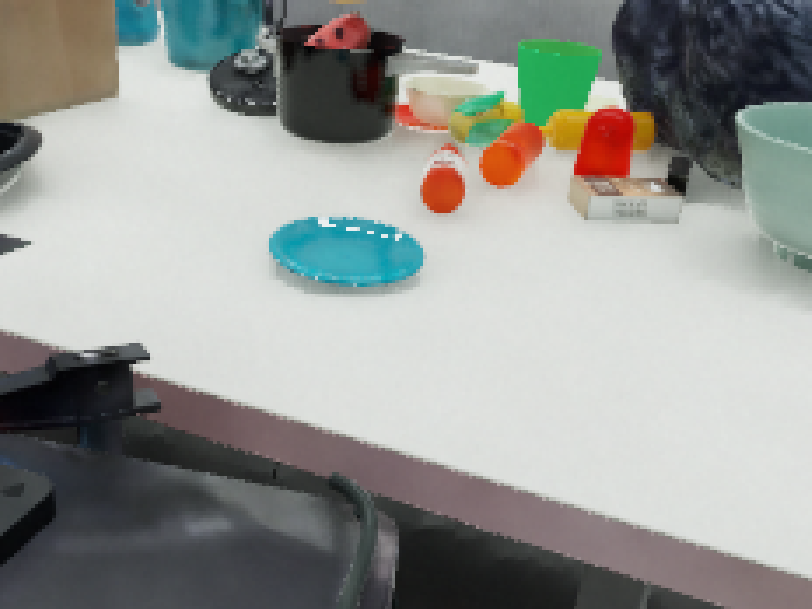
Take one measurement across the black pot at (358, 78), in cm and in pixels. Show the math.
Physical span ≈ 8.3 cm
Edges: (367, 42), (367, 143)
Apparent span = 143 - 42 = 101 px
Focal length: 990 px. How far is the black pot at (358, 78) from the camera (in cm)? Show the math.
Distance from the camera = focal length * physical span / apparent span = 990 * 8.3 / 101 = 81.4 cm
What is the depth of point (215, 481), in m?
0.411
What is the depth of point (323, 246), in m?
0.644
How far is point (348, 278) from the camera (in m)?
0.609
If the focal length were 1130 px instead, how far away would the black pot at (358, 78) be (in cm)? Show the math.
Distance from the camera = focal length * physical span / apparent span = 1130 * 8.3 / 101 = 92.9 cm
